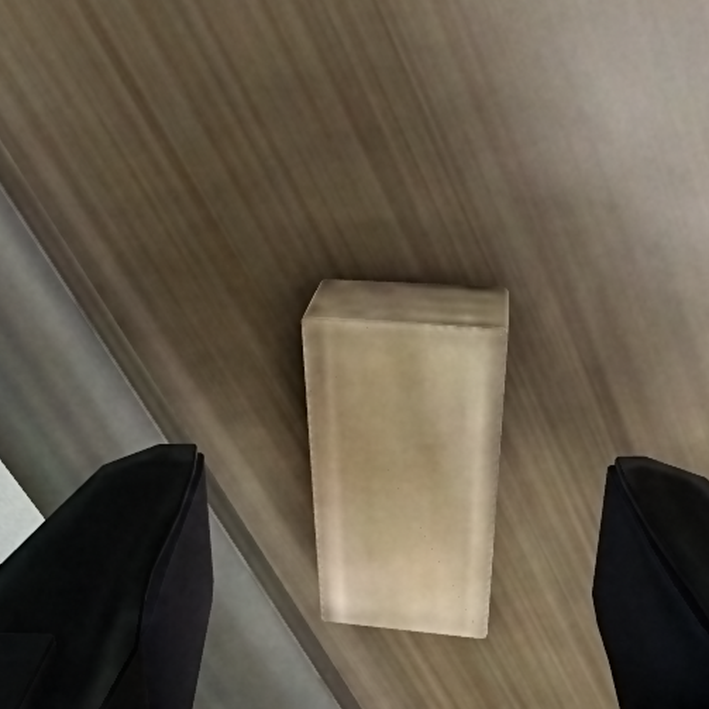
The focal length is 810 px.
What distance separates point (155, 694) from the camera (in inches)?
3.06

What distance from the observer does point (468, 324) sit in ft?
0.367

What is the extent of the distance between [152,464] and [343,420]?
0.032 m

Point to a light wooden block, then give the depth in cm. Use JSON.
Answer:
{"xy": [386, 505], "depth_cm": 12.8}

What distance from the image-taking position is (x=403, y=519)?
0.129 meters

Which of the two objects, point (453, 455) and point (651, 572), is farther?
point (453, 455)

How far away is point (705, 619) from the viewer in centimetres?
7.6

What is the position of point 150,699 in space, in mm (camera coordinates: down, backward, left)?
(33, -77, 19)

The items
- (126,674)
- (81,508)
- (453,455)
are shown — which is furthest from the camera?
(453,455)

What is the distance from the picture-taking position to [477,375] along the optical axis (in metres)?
0.114

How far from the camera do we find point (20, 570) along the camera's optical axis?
80mm

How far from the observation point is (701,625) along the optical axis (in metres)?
0.075

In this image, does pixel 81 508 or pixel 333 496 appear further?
pixel 333 496

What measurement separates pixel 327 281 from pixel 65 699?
0.244 ft

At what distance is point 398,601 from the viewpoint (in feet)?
0.452

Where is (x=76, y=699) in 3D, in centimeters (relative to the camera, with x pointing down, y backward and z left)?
(2.8, -6.7, 2.3)
